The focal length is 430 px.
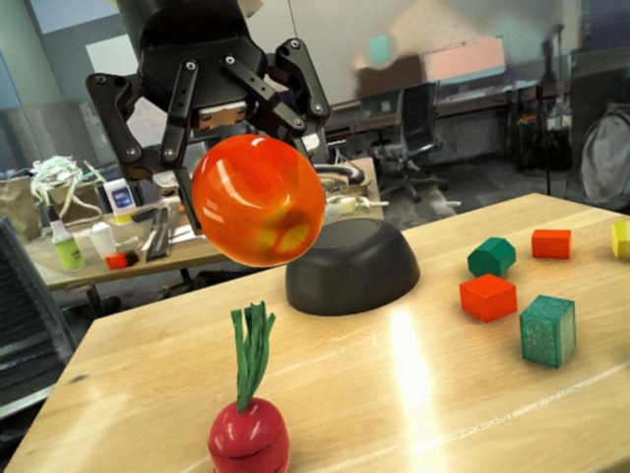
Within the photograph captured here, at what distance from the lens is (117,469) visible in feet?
1.063

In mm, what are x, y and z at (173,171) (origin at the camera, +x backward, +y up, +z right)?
(-249, 37, -81)

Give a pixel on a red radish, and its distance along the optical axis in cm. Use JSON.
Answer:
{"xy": [251, 448], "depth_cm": 25.3}

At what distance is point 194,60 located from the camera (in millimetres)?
269

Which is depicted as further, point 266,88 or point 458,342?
point 458,342

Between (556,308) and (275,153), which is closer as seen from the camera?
(275,153)

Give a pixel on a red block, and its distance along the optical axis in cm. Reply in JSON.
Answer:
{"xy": [477, 300], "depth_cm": 39.6}

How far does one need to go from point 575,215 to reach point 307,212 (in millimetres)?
506

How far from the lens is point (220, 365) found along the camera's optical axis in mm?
428

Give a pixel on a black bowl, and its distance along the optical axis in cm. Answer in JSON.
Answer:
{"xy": [382, 268], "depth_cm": 46.7}

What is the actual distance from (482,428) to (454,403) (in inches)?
1.13

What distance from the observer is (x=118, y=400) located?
1.341 ft

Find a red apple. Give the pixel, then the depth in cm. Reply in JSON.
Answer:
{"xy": [246, 218], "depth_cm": 22.2}

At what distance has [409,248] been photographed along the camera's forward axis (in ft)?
1.683

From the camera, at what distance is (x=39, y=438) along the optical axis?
0.381m

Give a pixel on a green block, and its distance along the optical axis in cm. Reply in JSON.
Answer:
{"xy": [504, 254], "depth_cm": 45.7}

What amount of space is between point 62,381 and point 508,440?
0.439 metres

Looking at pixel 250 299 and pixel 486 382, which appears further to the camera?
pixel 250 299

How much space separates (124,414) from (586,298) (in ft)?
1.422

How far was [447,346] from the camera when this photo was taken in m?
0.377

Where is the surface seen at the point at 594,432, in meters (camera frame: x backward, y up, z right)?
(-0.266, -0.120, 0.171)

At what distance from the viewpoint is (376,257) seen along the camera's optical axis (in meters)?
0.467
